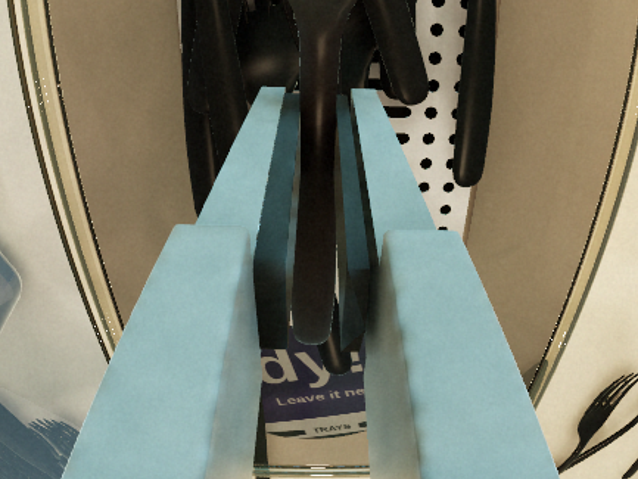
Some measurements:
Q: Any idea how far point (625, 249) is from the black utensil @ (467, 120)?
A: 10.4 centimeters.
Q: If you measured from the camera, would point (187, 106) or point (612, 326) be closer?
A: Point (187, 106).
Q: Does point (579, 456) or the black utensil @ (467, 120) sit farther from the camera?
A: Point (579, 456).
